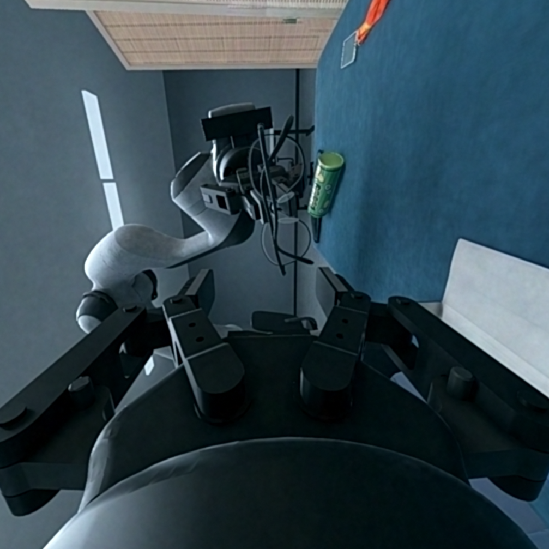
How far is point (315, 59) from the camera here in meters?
1.052

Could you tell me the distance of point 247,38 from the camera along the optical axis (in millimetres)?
928

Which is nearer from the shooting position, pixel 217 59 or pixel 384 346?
pixel 384 346

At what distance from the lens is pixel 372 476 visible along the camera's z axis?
2.7cm

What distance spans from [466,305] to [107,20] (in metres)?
1.609

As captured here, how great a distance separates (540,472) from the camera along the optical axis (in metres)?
0.065

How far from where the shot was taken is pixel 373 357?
63.0 centimetres

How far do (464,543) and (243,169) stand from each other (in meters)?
0.274

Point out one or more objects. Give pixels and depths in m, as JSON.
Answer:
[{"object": "green can", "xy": [320, 193], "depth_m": 0.663}]

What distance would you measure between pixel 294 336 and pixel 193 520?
65 millimetres

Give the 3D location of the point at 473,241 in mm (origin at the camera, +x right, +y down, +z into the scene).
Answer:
(212, -41, 258)

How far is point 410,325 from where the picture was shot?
0.095 metres

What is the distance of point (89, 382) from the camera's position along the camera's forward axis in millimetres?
66

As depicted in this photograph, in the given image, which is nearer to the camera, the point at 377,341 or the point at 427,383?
the point at 427,383

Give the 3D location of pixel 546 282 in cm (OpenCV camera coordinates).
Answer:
(21.5, 0.2, 20.0)

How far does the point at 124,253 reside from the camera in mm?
457

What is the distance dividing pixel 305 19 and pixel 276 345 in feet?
4.528

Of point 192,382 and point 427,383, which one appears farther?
point 427,383
